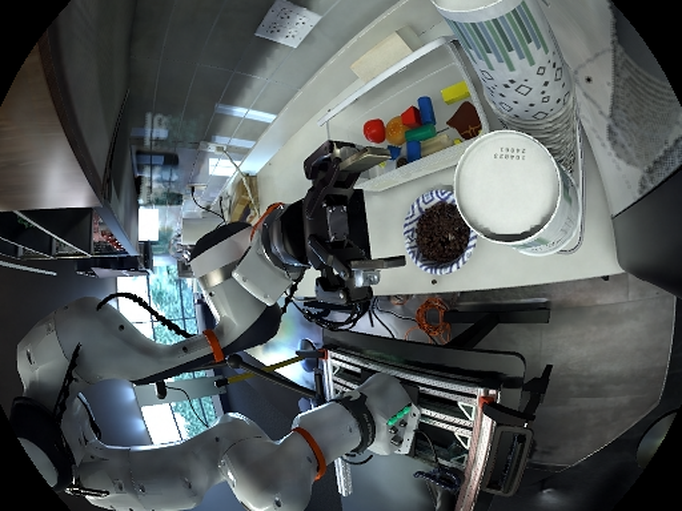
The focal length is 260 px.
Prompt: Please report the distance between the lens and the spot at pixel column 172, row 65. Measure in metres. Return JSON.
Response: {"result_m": 0.421}

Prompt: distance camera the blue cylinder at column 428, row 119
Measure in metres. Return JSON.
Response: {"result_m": 0.425}

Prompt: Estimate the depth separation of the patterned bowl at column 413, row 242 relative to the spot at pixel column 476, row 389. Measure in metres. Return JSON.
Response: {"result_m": 0.113}

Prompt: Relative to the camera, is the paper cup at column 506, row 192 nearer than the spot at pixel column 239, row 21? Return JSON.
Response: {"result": true}

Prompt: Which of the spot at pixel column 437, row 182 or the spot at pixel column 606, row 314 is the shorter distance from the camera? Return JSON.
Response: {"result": "spot at pixel column 437, row 182"}

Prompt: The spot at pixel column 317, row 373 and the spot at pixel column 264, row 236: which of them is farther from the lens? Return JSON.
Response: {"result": "spot at pixel column 317, row 373"}

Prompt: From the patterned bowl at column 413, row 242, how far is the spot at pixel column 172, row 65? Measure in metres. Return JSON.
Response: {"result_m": 0.729}

